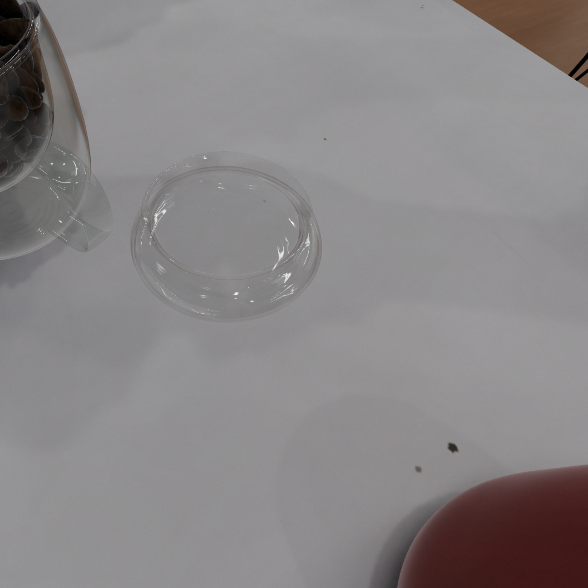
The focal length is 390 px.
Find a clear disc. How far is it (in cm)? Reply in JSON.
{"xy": [206, 228], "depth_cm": 19.8}
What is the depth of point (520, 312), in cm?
18.7
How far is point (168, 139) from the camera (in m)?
0.23
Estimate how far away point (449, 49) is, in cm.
28.5
